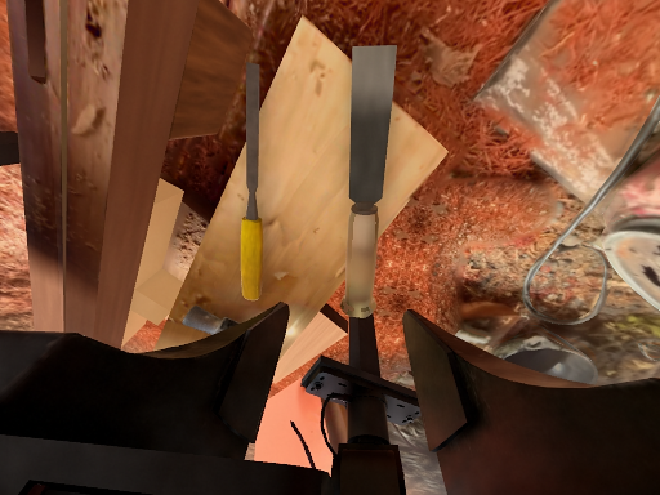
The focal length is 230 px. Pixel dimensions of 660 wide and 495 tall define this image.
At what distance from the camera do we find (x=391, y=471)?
0.262 metres

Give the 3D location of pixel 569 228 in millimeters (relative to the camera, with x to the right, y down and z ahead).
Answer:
(457, -36, 430)

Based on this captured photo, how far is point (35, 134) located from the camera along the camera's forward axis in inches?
9.69

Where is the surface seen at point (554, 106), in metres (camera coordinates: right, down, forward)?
(0.323, -0.203, 0.323)

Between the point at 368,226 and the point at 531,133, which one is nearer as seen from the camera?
the point at 368,226

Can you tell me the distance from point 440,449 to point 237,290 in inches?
10.79

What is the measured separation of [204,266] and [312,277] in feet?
0.459

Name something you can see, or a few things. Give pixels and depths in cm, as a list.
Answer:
- wide wooden handled chisel (362, 230): 21.5 cm
- yellow handled chisel (248, 228): 23.7 cm
- grey cable (654, 112): 30.6 cm
- wooden block (163, 288): 51.4 cm

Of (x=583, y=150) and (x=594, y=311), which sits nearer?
(x=583, y=150)

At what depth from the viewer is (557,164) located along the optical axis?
1.240 feet

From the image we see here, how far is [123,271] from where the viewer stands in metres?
0.396

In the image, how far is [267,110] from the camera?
0.645 ft

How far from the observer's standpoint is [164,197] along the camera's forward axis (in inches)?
15.47

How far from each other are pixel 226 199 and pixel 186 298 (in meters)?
0.174

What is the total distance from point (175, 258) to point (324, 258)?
43.1 cm

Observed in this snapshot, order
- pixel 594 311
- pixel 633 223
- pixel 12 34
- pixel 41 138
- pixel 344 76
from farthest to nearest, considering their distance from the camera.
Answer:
pixel 594 311 → pixel 633 223 → pixel 41 138 → pixel 12 34 → pixel 344 76

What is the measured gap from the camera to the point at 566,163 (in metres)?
0.370

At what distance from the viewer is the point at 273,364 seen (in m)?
0.120
